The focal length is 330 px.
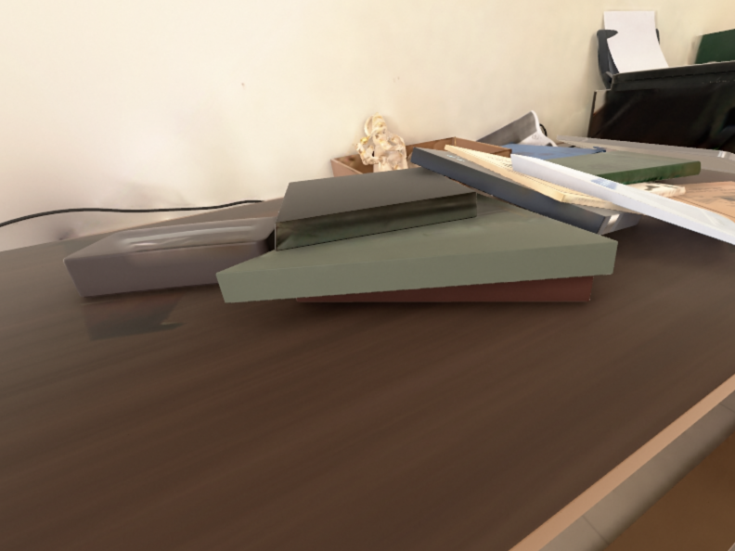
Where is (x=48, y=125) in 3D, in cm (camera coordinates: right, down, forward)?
(-44.8, -21.9, 48.9)

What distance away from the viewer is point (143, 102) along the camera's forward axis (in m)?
0.511

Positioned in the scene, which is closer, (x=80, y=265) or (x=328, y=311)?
(x=328, y=311)

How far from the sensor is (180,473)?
0.168 m

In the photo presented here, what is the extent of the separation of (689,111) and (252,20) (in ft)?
2.751

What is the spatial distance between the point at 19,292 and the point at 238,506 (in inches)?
15.60

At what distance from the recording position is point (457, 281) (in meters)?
0.224

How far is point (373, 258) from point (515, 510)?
0.149m

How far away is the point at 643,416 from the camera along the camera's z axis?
0.498ft

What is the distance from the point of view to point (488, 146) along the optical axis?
588 millimetres

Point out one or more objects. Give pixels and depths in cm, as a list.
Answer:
- navy book (485, 184): 30.6 cm
- light blue book (537, 169): 29.3 cm
- grey green book (320, 269): 22.9 cm
- dark book (431, 195): 27.5 cm
- translucent plastic sheet (726, 159): 35.6 cm

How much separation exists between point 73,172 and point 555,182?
0.663m

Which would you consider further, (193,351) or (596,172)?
(596,172)

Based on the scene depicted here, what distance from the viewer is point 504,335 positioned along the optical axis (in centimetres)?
21.4

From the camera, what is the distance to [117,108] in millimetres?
505

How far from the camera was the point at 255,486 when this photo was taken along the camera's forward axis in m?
0.157

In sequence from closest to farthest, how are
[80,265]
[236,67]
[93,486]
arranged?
[93,486]
[80,265]
[236,67]

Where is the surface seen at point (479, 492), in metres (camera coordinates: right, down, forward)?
(0.046, 0.086, 0.138)
